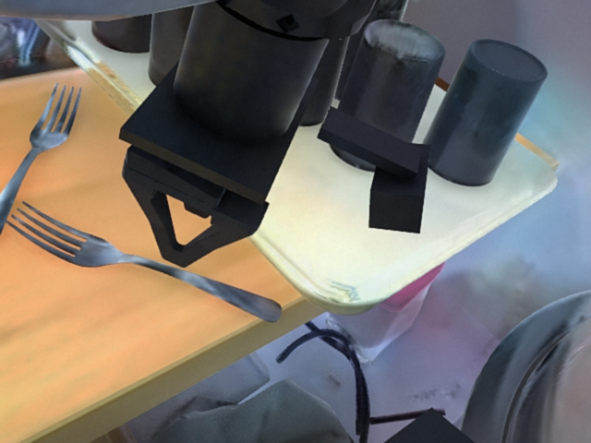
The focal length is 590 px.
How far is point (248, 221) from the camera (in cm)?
26.9
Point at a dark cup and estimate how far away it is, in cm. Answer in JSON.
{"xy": [480, 110], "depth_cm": 46.1}
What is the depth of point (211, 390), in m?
0.536
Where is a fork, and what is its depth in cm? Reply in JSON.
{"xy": [100, 251], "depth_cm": 38.0}
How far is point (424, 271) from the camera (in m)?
0.405
